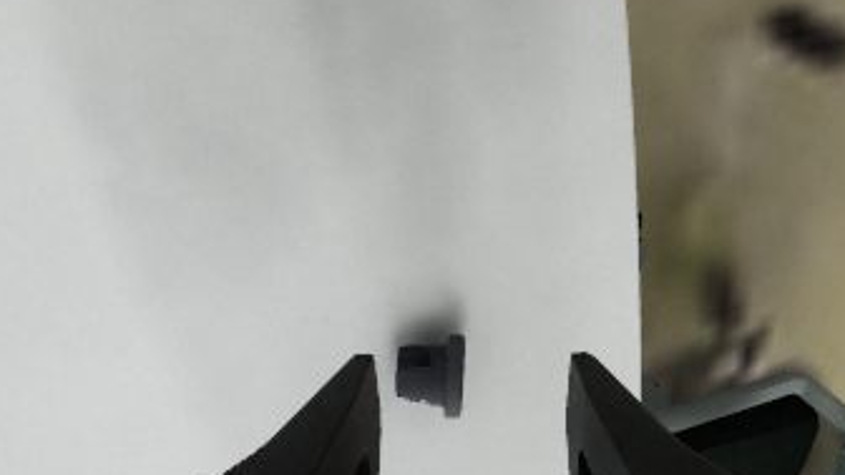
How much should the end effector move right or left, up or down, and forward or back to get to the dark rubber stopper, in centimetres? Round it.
1 cm to the left, 3 cm down, 3 cm forward
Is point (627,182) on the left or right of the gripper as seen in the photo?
right
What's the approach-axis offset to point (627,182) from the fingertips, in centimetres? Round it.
7 cm
